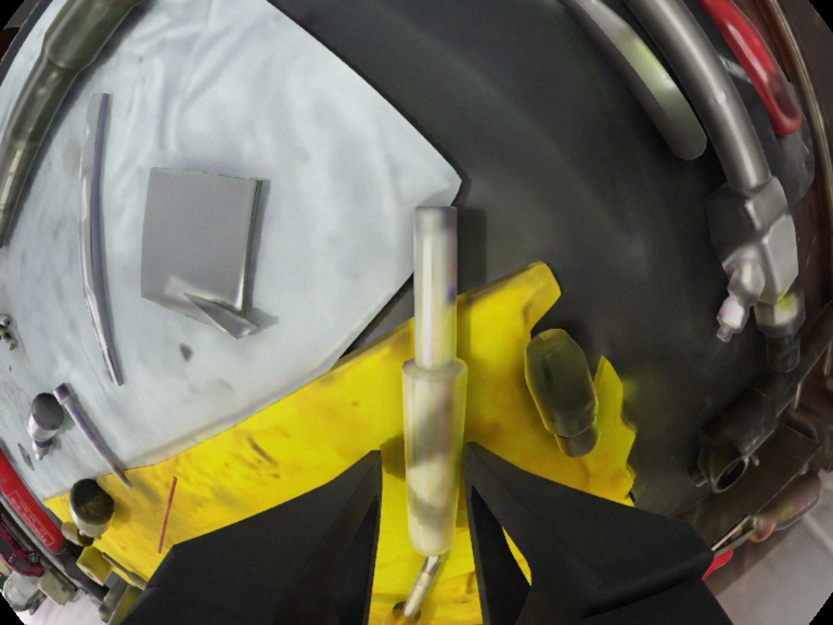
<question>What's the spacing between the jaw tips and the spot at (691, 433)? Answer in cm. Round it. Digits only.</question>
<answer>12</answer>
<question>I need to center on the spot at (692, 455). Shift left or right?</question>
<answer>right</answer>
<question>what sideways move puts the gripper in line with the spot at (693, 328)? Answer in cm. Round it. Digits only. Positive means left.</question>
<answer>-10</answer>
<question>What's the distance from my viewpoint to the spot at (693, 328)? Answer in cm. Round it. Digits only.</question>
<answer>10</answer>
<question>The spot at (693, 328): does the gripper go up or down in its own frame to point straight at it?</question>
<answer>up</answer>
